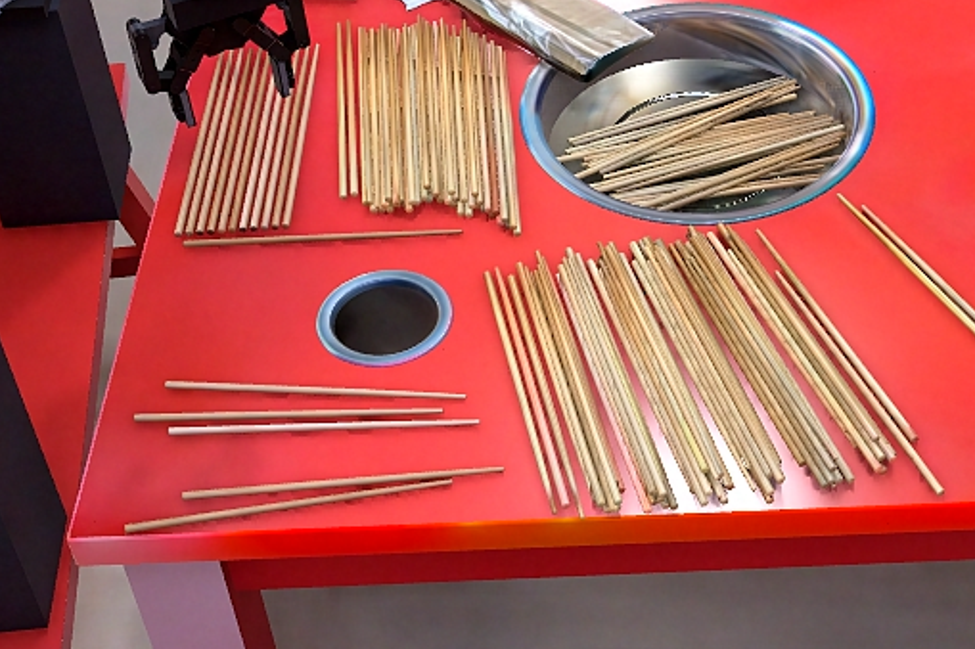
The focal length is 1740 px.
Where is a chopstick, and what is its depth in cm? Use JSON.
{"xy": [640, 349], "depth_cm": 155.4}
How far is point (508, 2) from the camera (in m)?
1.921
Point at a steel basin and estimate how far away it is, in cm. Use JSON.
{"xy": [652, 83], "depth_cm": 196.2}
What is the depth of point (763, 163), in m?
1.834
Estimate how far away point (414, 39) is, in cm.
190.3
